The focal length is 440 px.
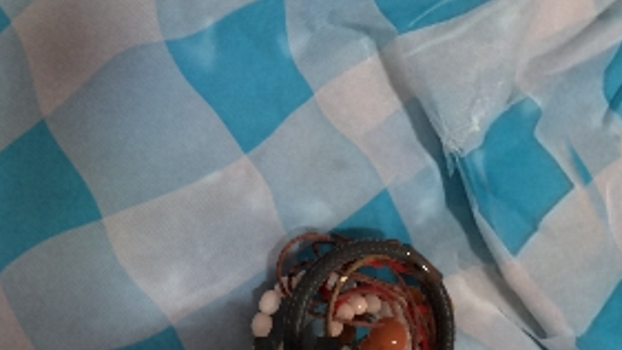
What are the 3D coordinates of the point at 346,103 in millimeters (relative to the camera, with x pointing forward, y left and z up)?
(205, -14, 32)

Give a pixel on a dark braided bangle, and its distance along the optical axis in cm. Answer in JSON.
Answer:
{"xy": [299, 306], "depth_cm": 16.5}

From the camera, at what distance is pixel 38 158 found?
6.01 inches

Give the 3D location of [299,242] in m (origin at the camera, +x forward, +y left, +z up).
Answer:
(0.189, 0.007, -0.030)

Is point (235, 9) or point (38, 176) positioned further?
point (235, 9)

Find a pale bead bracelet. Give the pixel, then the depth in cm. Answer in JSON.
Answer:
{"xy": [366, 302], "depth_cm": 18.7}

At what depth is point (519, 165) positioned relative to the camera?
0.751ft

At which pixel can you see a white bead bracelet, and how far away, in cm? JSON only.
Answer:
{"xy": [264, 317], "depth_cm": 17.8}

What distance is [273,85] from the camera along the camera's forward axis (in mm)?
199

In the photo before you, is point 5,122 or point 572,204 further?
point 572,204

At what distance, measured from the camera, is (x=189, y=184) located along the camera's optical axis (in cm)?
16.4

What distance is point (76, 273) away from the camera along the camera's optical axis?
0.520 ft

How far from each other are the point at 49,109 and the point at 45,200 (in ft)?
0.114

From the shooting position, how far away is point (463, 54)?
0.214 meters

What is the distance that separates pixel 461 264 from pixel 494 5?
0.120 m

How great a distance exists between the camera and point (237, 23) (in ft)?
0.599

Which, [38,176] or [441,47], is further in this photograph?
[441,47]

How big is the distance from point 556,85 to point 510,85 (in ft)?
0.082

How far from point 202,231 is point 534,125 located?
167 mm

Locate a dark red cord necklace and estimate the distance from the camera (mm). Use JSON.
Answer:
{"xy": [386, 344], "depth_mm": 174}

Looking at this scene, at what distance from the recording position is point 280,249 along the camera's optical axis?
188 millimetres
